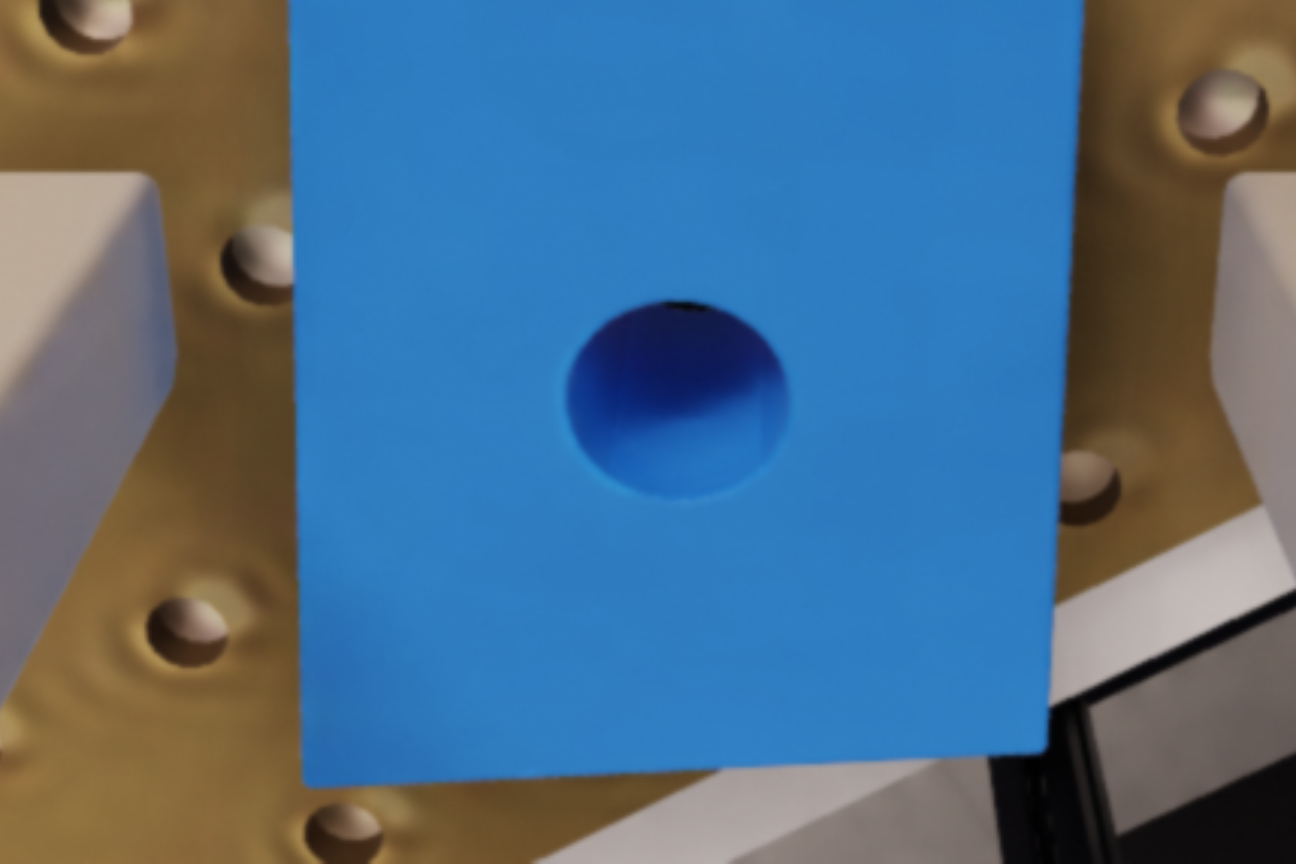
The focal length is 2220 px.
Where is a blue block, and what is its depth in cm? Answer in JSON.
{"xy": [714, 46], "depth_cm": 14.3}
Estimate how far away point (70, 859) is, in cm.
20.9
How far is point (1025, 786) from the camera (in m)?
1.094
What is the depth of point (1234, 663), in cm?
136.9
